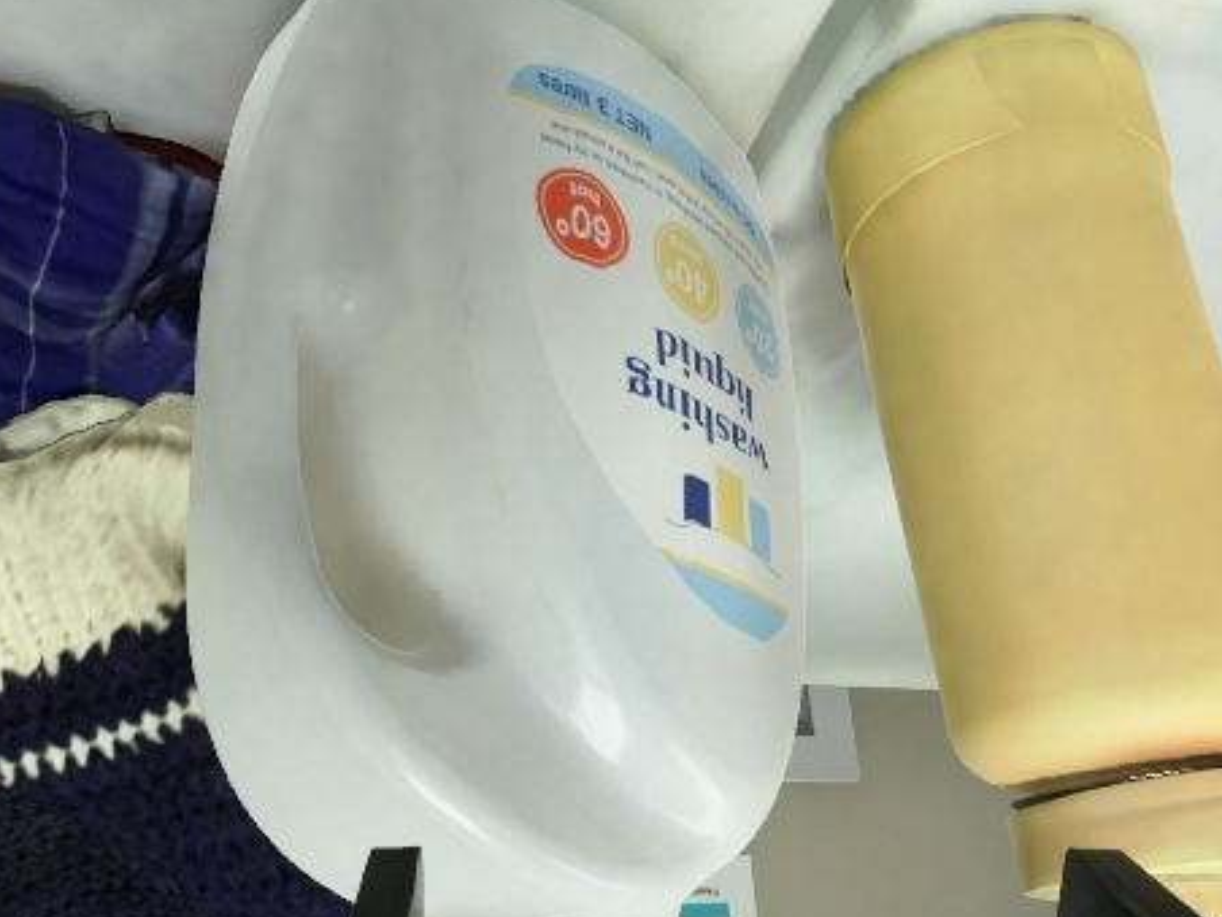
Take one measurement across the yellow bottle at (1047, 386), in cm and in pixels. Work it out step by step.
Physical size ≈ 20.8 cm
Endpoints: (965, 35), (1139, 778)
Apparent size = √((1139 − 965)² + (778 − 35)²) = 763 px
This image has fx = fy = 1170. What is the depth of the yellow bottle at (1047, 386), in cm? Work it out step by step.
Distance from the camera = focal length × physical size / apparent size = 1170 × 20.8 / 763 = 31.9 cm
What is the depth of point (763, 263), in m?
0.36
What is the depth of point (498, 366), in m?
0.27
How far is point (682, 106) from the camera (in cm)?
33.7
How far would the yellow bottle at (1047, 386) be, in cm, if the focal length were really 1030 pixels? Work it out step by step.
Distance from the camera = focal length × physical size / apparent size = 1030 × 20.8 / 763 = 28.1 cm
